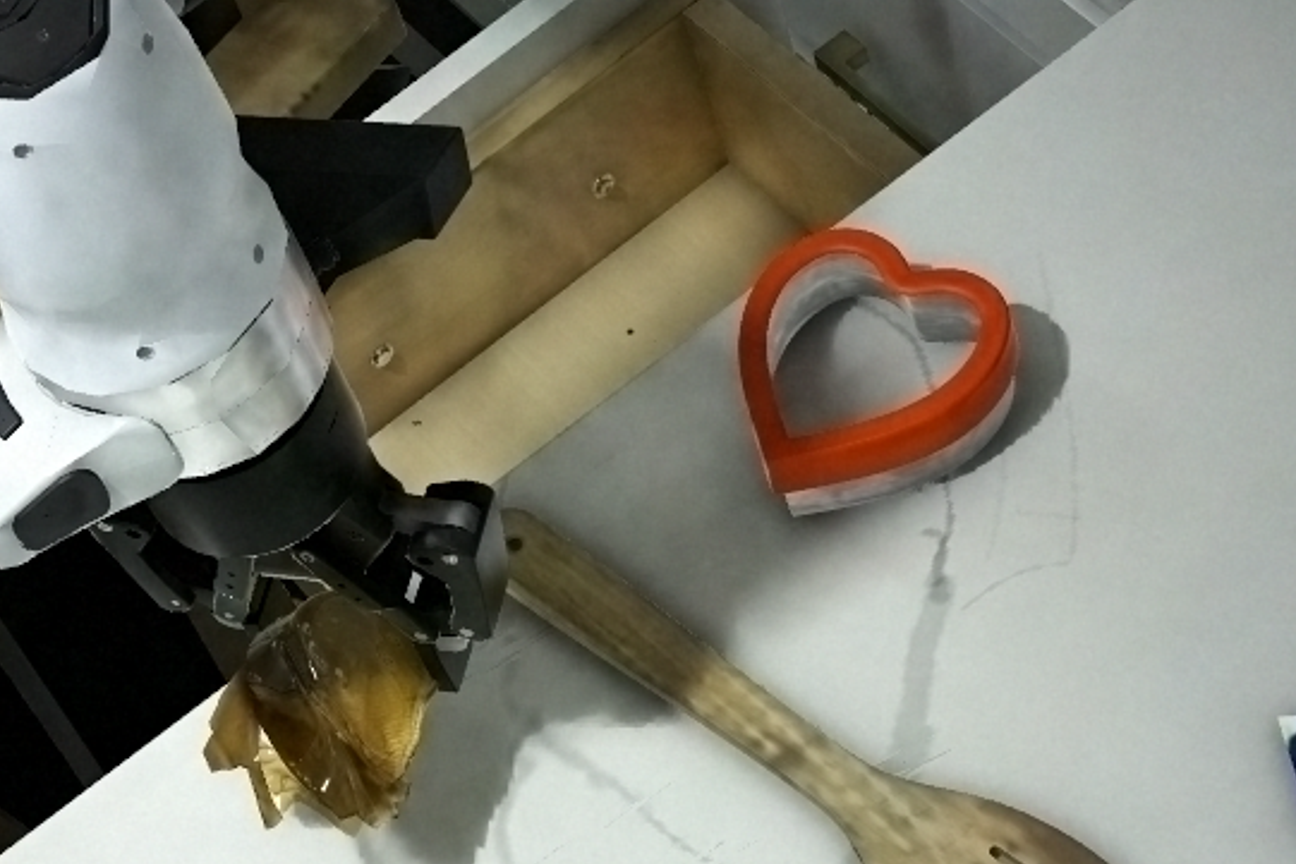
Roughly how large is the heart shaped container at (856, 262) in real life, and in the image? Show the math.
True size ≈ 9.8 cm
Opposite edges: (742, 392), (1013, 324)
Apparent size = √((1013 − 742)² + (392 − 324)²) = 279 px
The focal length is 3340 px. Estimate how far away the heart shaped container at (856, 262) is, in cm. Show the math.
Depth = focal length × true size ÷ apparent size = 3340 × 9.8 ÷ 279 = 117.3 cm
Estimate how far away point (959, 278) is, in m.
1.192
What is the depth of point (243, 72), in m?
1.671
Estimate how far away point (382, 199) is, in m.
1.027
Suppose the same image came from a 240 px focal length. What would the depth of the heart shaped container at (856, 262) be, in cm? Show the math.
Depth = focal length × true size ÷ apparent size = 240 × 9.8 ÷ 279 = 8.4 cm
